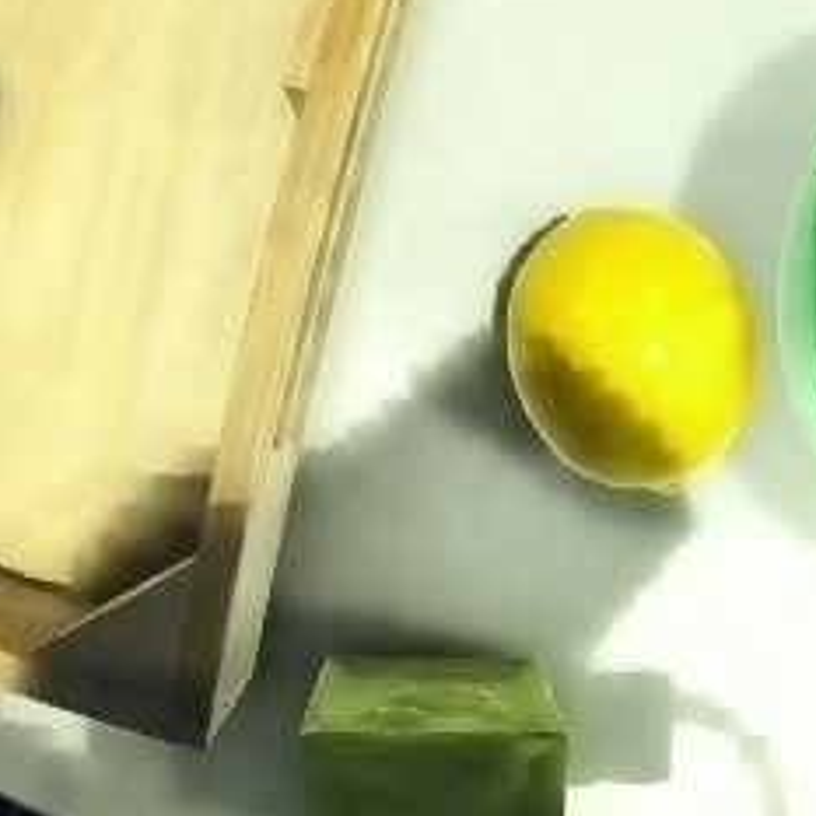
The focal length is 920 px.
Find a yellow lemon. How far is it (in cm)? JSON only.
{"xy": [628, 344], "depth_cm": 17.2}
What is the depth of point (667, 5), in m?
0.222
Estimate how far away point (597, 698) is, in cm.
22.7
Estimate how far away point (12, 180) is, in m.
0.216
